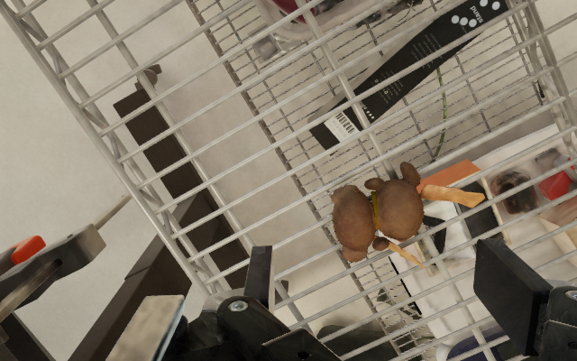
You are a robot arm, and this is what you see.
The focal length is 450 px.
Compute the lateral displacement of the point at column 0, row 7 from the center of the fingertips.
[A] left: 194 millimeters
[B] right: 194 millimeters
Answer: [A]
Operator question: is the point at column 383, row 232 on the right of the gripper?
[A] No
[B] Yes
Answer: [B]
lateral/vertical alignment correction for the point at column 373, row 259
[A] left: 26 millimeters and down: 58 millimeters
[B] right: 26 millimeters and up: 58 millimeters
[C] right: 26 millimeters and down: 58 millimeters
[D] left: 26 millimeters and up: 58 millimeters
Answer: [C]
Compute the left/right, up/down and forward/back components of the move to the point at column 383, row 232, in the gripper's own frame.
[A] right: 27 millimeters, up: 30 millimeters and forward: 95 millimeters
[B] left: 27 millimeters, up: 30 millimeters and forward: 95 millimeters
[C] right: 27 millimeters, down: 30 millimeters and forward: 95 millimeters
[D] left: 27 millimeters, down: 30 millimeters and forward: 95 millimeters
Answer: [C]
